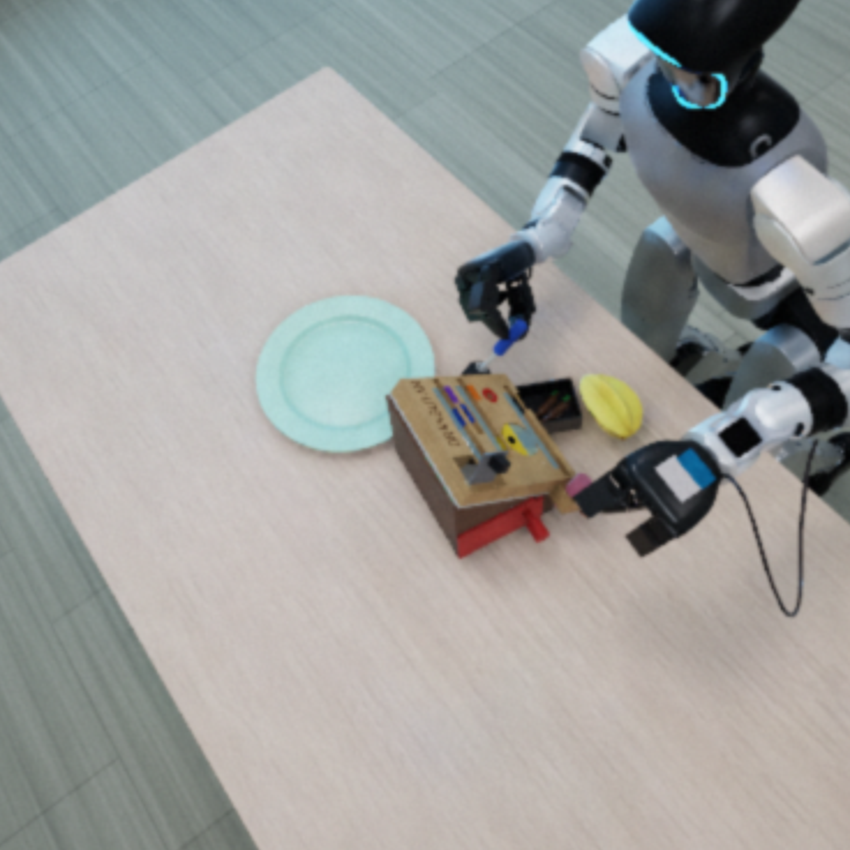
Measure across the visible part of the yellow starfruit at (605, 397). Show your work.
True size: about 9.3 cm
Edge pixels: (584, 376), (637, 429)
Size in pixels = sqrt((637 - 584)^2 + (429 - 376)^2) = 75 px
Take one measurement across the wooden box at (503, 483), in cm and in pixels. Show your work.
True size: about 22.2 cm
Edge pixels: (440, 376), (538, 542)
Size in pixels = sqrt((538 - 440)^2 + (542 - 376)^2) = 193 px
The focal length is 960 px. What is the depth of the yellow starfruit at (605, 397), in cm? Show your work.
Distance from the camera = focal length * true size / size in pixels = 960 * 9.3 / 75 = 119.0 cm
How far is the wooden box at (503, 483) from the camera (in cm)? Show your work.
Distance from the camera = focal length * true size / size in pixels = 960 * 22.2 / 193 = 110.4 cm
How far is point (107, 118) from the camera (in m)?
2.71
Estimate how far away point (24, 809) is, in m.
1.74
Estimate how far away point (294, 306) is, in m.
1.42
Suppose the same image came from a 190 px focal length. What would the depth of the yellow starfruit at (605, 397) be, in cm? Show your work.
Distance from the camera = focal length * true size / size in pixels = 190 * 9.3 / 75 = 23.6 cm
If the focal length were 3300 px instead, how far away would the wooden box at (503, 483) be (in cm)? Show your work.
Distance from the camera = focal length * true size / size in pixels = 3300 * 22.2 / 193 = 379.6 cm
